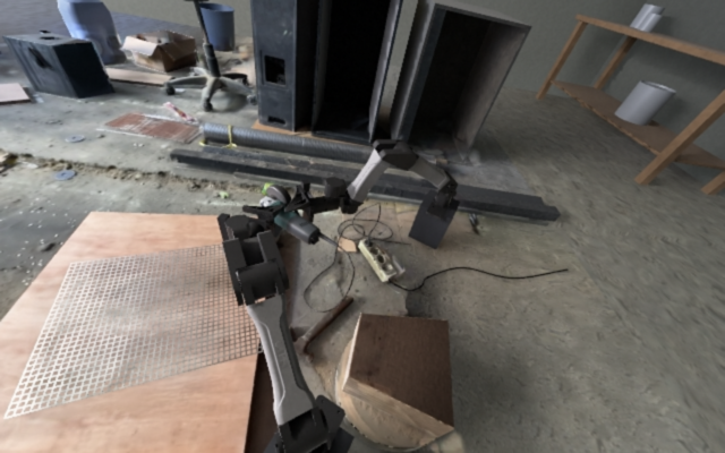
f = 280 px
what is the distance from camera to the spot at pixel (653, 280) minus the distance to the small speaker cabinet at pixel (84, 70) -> -21 centimeters
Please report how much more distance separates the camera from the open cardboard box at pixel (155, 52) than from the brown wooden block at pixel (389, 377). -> 127 centimeters
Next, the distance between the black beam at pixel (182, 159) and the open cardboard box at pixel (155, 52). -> 129 centimeters
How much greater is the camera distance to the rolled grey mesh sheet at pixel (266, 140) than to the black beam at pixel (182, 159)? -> 20 centimeters
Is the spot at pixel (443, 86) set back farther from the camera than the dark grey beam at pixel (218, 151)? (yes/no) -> yes
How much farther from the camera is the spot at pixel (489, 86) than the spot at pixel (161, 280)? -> 74 centimeters
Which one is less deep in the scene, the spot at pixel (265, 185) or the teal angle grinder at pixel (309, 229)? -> the teal angle grinder at pixel (309, 229)
